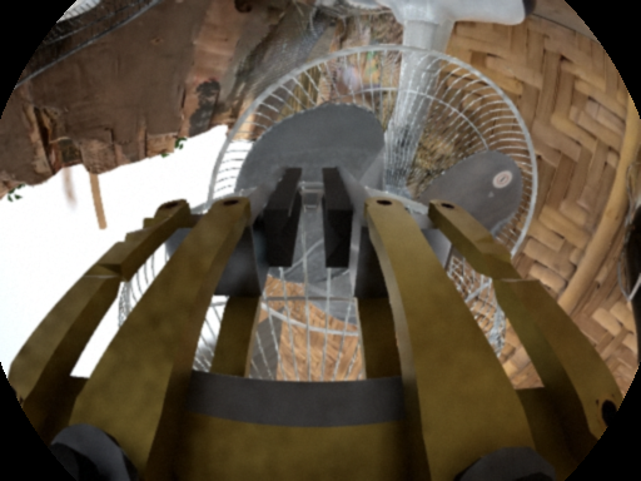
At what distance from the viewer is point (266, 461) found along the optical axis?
0.52 inches

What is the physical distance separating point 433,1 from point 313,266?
0.38 metres

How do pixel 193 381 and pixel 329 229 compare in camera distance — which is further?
pixel 329 229

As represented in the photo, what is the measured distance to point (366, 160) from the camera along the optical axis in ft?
0.83

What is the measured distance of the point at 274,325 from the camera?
1.89 meters

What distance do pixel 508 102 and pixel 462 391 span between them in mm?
296

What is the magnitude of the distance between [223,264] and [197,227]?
0.040ft

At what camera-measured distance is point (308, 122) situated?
225mm

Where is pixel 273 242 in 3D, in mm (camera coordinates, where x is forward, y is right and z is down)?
(72, -14, 1)

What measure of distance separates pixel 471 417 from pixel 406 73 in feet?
1.14

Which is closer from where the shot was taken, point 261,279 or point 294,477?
point 294,477

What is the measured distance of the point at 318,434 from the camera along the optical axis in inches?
0.63

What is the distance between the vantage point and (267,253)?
0.07 metres

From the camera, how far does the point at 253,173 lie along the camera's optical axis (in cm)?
23.9

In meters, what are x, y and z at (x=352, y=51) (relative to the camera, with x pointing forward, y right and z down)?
(0.157, 0.027, -0.162)

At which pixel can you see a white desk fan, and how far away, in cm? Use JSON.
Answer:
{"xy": [422, 50], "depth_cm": 14.9}

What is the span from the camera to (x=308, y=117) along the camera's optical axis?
222 mm

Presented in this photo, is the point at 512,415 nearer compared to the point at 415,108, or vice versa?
the point at 512,415
